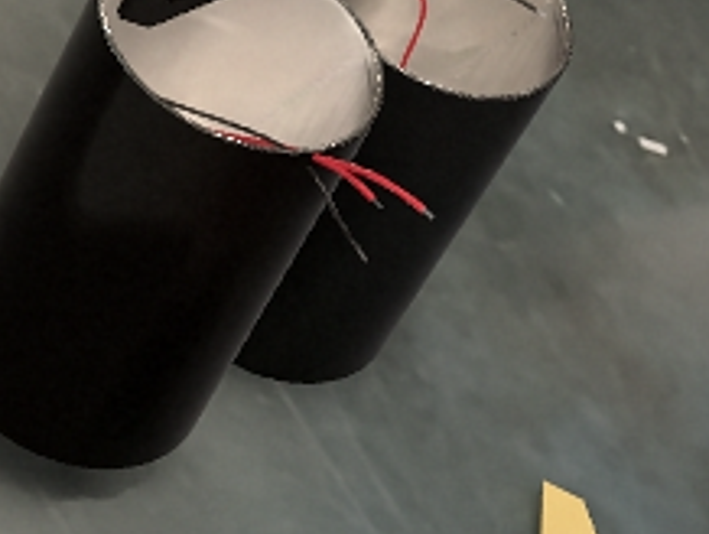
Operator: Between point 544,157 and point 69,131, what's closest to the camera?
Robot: Point 69,131
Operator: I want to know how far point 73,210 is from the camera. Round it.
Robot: 3 feet
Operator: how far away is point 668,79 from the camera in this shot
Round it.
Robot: 5 feet
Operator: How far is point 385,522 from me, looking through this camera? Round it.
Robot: 4 feet
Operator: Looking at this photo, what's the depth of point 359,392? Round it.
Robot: 4 feet
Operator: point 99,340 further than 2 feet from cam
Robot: Yes
